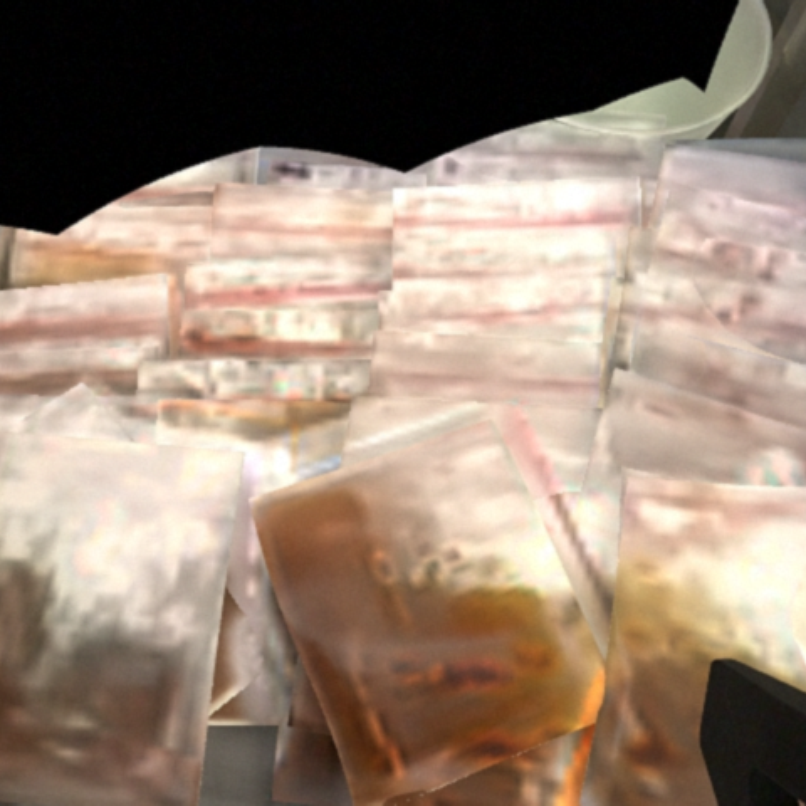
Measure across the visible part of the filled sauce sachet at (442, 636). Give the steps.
True size ≈ 8.8 cm
Endpoints: (375, 456), (491, 765)
Apparent size = √((491 - 375)² + (765 - 456)²) = 330 px
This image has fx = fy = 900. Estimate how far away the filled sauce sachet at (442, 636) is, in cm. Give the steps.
Distance from the camera = focal length × true size / apparent size = 900 × 8.8 / 330 = 24.0 cm
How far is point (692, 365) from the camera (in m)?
0.28
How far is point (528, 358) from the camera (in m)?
0.28
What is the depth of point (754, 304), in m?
0.28
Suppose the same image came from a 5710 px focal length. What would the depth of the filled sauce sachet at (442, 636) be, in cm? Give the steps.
Distance from the camera = focal length × true size / apparent size = 5710 × 8.8 / 330 = 152.3 cm
